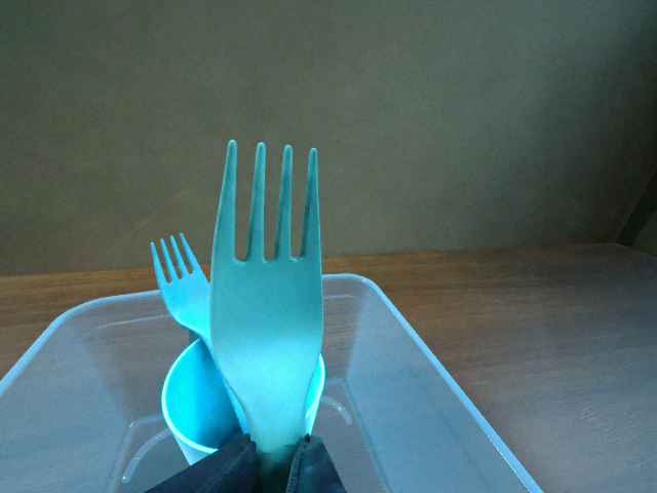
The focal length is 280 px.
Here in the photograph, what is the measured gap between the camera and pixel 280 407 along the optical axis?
0.060 m

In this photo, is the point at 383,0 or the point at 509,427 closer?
the point at 509,427

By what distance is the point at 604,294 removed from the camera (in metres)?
0.403

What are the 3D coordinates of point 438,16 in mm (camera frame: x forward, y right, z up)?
(333, 131, 273)

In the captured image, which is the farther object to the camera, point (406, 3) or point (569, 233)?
point (569, 233)

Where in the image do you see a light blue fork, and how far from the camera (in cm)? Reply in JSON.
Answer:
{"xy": [185, 296], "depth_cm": 15.7}

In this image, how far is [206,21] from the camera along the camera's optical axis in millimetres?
282

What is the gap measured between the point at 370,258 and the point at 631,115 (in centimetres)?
49.6

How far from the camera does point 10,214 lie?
309 millimetres

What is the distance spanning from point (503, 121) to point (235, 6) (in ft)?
1.250

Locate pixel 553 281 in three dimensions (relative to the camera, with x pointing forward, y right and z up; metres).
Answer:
(0.425, 0.342, -0.054)

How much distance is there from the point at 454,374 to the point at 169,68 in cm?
41.3

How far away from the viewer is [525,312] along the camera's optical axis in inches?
13.74

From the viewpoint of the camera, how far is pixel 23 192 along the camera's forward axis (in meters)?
0.304

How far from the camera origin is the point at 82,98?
0.283m

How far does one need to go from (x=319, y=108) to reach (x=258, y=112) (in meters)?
0.075

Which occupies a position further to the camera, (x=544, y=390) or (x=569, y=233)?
(x=569, y=233)

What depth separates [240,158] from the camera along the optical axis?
34.6 centimetres

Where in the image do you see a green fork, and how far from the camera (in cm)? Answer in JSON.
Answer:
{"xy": [279, 339], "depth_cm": 6.5}
